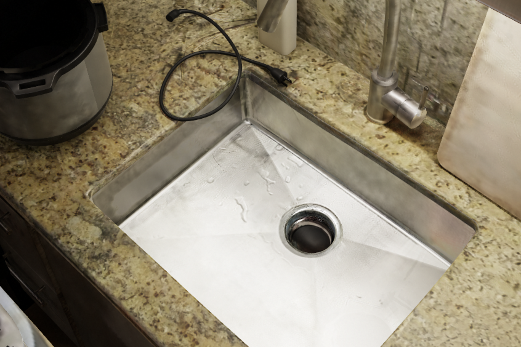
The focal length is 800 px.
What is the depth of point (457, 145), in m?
1.295
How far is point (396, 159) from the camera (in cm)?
136.1
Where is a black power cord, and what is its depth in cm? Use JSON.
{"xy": [276, 71], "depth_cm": 147.9}
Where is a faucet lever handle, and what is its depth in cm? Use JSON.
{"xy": [412, 114], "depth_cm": 132.5}
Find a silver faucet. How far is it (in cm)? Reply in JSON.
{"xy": [387, 100], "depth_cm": 135.5}
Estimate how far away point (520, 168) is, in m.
1.221
